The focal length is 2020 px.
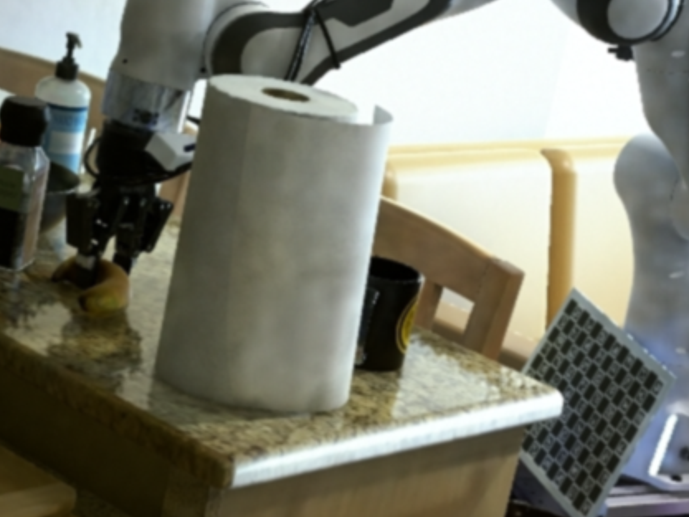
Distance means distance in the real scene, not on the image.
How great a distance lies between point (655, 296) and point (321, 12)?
596 millimetres

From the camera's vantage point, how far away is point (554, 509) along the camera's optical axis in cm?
235.2

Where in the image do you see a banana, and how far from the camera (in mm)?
(109, 303), 1987 mm

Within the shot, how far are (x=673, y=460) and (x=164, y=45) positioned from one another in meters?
0.803

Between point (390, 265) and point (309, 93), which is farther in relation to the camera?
point (390, 265)

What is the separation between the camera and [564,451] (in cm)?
236.7

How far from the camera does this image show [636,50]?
7.269 ft

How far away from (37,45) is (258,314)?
1.304 meters

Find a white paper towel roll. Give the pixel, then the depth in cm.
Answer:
[296, 220], 179.9 cm

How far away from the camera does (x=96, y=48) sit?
3.105 metres

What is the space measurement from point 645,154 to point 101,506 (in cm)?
83.2

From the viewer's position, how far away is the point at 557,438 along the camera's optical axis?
2391 millimetres

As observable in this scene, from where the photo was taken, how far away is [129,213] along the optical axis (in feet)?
6.817

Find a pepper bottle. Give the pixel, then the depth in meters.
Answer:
[12, 228], 2.090 meters

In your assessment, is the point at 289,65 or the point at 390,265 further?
the point at 390,265

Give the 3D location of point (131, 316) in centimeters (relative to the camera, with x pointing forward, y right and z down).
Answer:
(204.4, -21.5, 5.8)

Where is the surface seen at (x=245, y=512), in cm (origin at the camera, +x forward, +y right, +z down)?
(180.7, -8.9, 22.7)

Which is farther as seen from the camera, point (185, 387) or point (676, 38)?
point (676, 38)

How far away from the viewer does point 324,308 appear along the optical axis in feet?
6.032

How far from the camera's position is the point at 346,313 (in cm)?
185.8

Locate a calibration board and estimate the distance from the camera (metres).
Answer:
[575,360], 2.429 metres
